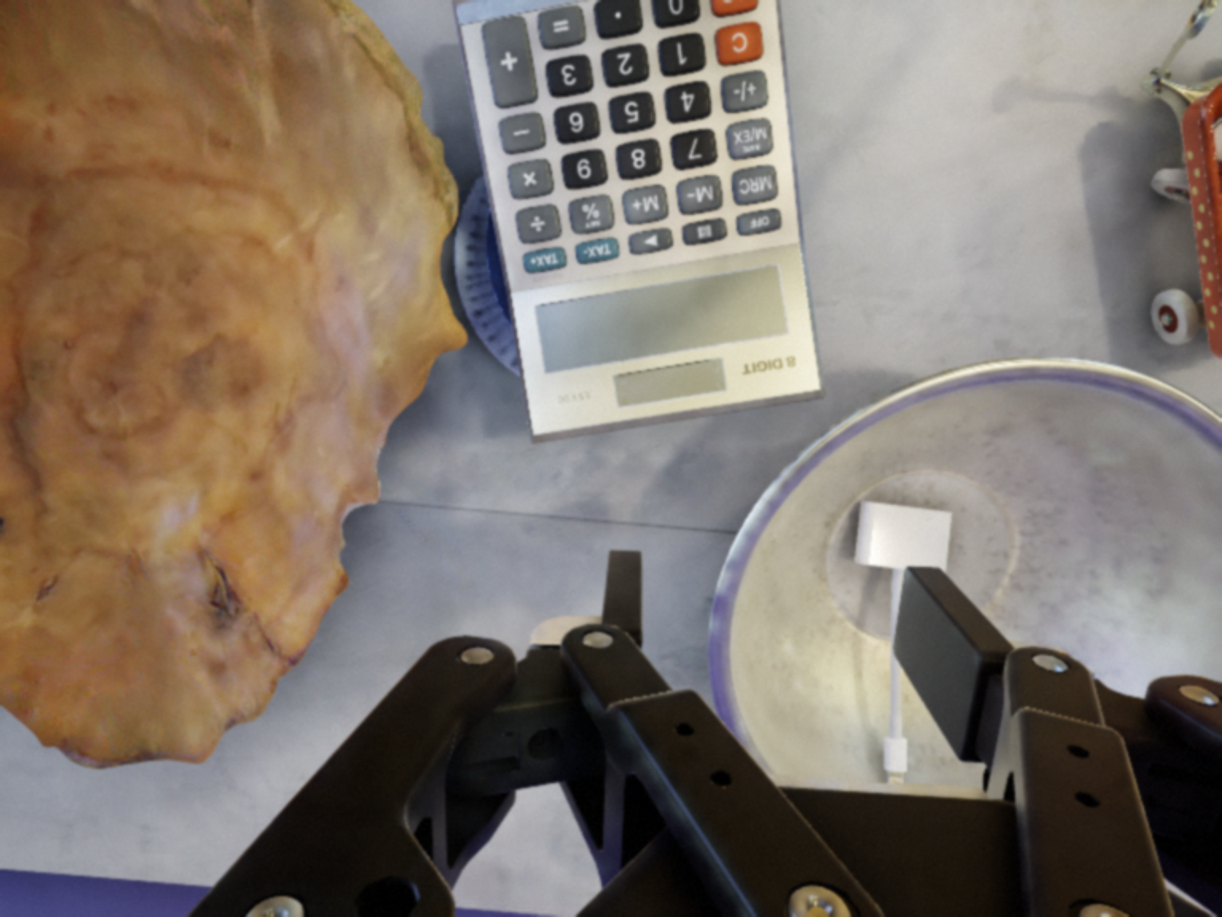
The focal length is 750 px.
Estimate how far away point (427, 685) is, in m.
0.10
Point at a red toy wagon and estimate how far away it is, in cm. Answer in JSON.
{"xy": [1205, 188], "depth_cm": 25.3}
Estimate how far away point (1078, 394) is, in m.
0.26
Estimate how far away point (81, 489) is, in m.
0.32
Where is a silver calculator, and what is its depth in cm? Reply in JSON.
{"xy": [635, 124], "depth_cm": 24.0}
